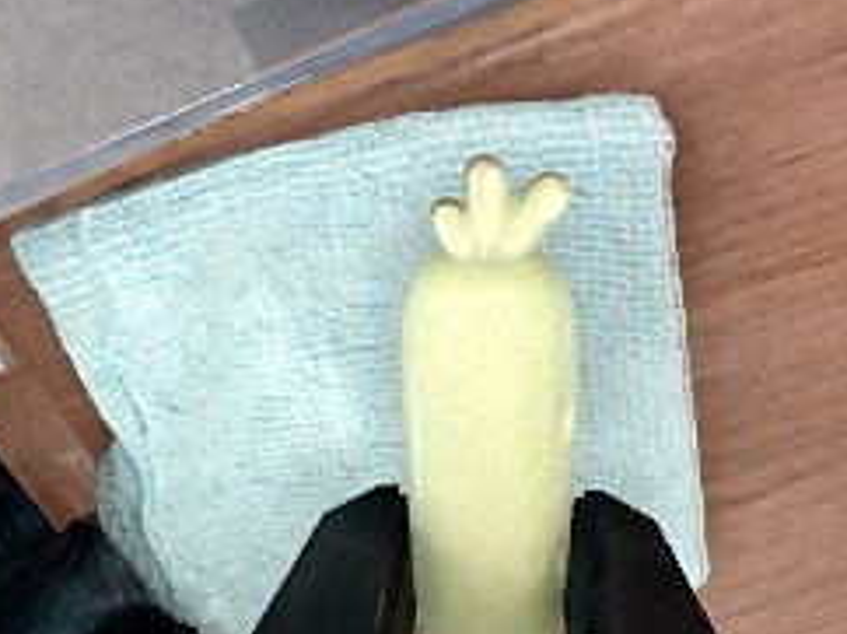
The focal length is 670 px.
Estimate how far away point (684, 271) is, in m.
0.121
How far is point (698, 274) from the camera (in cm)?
12.1
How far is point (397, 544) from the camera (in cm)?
8.5
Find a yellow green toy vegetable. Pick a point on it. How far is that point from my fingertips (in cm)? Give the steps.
Where the fingertips would meet: at (491, 555), depth ≈ 9.5 cm
Yellow green toy vegetable: at (523, 383), depth ≈ 7.6 cm
Forward = object depth - fingertip depth = 7.6 - 9.5 = -1.9 cm
Right of the fingertips ≈ 0.4 cm
Down from the fingertips ≈ -2.9 cm
Distance = √(forward² + right² + down²) = √((-1.9)² + 0.4² + (-2.9)²) = 3.5 cm
